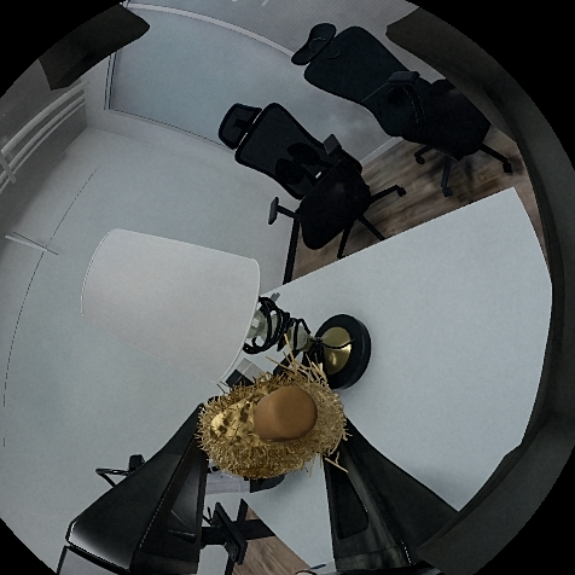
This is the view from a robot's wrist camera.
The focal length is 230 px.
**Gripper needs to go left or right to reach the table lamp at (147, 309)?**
Left.

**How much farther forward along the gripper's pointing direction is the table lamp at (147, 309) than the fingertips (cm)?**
10.9 cm.

